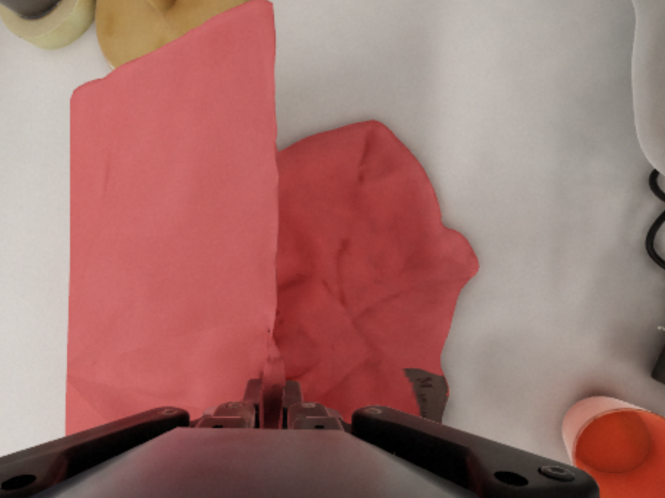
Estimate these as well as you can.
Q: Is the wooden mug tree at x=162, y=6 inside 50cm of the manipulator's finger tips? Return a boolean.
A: true
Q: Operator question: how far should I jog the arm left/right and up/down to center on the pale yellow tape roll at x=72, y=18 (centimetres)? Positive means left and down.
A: [19.5, -29.5]
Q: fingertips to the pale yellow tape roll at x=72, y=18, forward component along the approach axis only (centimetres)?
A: 19.6
